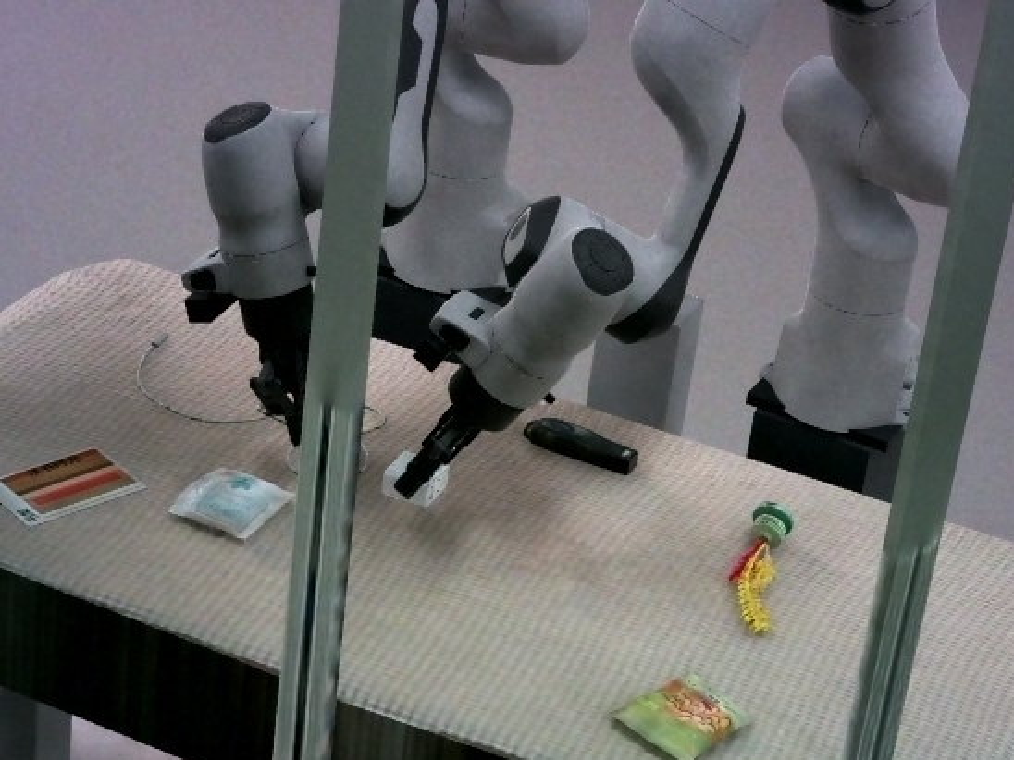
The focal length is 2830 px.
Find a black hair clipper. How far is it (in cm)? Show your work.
Position in the image: (556, 429)
Endpoints: (525, 425), (636, 462)
Apparent size = √((636 - 525)² + (462 - 425)²) = 117 px
Actual size ≈ 13.0 cm
Depth = focal length × actual size / apparent size = 2830 × 13.0 / 117 = 314.4 cm
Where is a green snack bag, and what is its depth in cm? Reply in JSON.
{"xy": [683, 709], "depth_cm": 261.1}
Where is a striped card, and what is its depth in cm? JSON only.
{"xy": [60, 500], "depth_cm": 281.7}
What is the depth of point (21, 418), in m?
2.941
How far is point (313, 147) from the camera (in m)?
2.757
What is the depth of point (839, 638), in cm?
278.3
